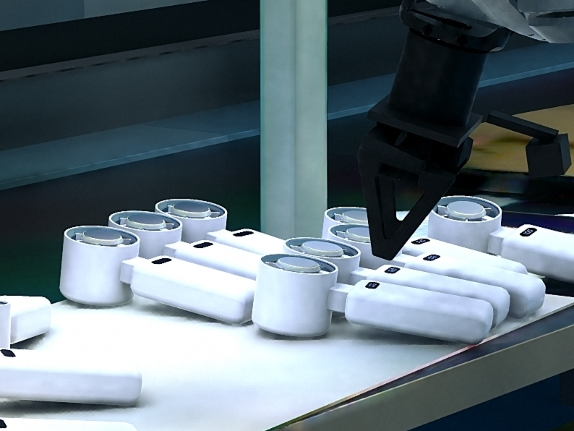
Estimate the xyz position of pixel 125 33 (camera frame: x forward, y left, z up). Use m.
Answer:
(3.707, 0.220, 0.248)

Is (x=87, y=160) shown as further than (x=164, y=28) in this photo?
No

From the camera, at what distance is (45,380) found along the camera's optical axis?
67.73 inches

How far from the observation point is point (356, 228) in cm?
204.5

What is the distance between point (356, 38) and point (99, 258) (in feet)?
5.485

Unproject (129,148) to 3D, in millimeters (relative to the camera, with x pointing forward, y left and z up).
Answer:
(2730, 158, 67)

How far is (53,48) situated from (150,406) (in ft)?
6.114

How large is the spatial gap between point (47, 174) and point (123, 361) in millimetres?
864

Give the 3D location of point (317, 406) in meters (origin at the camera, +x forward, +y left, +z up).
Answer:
(1.741, -0.019, -0.122)

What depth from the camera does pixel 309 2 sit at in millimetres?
2189

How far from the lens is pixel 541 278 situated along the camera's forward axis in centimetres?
212.7

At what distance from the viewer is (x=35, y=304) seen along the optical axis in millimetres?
1910

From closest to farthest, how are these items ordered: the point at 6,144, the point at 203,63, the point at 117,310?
the point at 117,310
the point at 6,144
the point at 203,63

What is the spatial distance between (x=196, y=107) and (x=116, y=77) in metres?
0.276

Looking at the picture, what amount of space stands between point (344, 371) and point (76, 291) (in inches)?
10.94

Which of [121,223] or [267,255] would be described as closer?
[267,255]

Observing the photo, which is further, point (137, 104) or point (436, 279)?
point (137, 104)

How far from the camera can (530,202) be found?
2447 millimetres

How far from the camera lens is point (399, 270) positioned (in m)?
1.976

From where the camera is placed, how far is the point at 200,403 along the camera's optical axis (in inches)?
68.83

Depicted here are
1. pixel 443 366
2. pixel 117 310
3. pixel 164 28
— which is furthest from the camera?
pixel 164 28

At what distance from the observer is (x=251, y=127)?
2.857 metres

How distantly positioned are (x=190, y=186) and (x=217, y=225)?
43.3 cm
